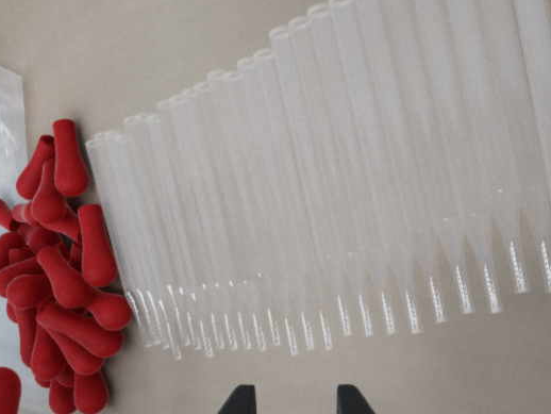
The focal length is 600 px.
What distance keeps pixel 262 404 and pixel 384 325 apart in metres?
0.064

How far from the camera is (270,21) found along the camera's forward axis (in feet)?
0.643

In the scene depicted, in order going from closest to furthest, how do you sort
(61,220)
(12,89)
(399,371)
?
1. (399,371)
2. (61,220)
3. (12,89)

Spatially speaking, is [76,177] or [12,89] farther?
[12,89]

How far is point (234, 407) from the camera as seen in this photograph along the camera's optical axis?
93mm

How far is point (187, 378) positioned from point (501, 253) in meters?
0.144

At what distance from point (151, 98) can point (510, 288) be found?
162 mm

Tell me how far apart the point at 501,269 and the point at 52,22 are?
25.6 cm

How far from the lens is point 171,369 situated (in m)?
0.250

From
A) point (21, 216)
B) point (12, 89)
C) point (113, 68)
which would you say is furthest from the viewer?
point (12, 89)

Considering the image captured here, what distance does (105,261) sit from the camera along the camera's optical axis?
0.872 feet

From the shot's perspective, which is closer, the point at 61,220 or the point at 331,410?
the point at 331,410

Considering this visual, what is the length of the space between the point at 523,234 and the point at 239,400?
0.083 m

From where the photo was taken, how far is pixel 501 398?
0.149 metres

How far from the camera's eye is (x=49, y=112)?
314 millimetres

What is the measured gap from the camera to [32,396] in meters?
0.347

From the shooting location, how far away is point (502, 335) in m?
0.148

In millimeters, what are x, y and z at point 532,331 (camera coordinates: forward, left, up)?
(143, -61, -29)

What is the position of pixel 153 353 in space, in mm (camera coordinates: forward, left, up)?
(259, 52, -63)

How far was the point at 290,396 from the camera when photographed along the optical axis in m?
0.202

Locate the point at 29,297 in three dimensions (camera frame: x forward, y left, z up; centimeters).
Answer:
(27.1, 11.0, -4.0)

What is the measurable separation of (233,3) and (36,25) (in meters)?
0.160

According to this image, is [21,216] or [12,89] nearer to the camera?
[21,216]
